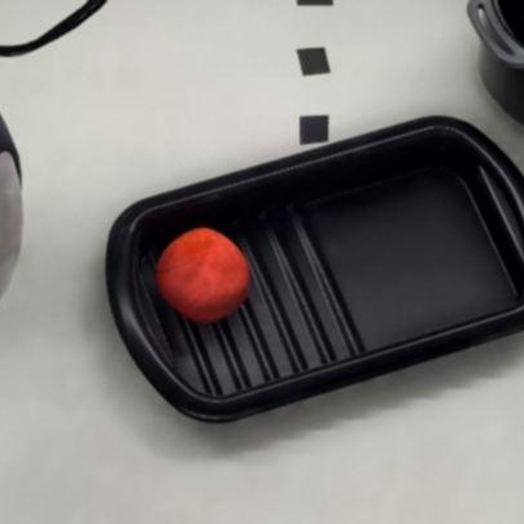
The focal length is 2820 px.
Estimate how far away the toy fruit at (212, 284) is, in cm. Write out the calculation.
True size ≈ 5.4 cm
Edges: (171, 243), (237, 309)
Size in pixels = √((237 - 171)² + (309 - 243)²) = 93 px
Depth = focal length · true size / size in pixels = 2820 · 5.4 / 93 = 163.7 cm
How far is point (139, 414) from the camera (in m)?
1.61
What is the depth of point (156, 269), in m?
1.66
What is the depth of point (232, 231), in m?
1.67
